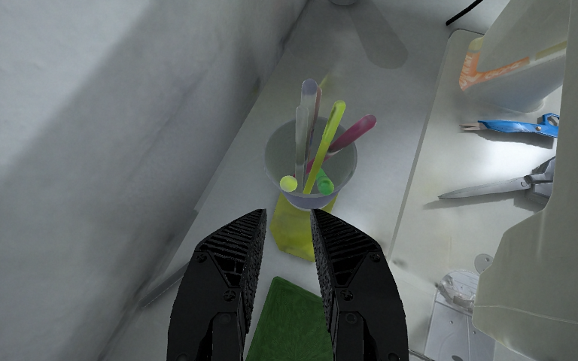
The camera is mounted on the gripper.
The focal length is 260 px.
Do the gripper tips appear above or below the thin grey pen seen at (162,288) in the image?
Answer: above
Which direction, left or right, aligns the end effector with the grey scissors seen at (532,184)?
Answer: right
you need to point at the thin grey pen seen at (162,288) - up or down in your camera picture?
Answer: down
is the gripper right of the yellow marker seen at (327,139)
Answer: no
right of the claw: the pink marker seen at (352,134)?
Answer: yes
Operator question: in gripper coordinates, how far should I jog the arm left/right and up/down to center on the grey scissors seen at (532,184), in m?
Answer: 0.289m right, 0.052m down
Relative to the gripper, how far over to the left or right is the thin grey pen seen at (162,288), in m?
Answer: 0.136m left
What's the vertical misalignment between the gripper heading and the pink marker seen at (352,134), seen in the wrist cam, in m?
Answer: 0.029m up
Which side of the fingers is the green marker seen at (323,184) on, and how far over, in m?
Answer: 0.028m right
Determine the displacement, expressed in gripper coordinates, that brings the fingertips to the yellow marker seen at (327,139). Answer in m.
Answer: 0.035m right, 0.020m up, 0.086m forward
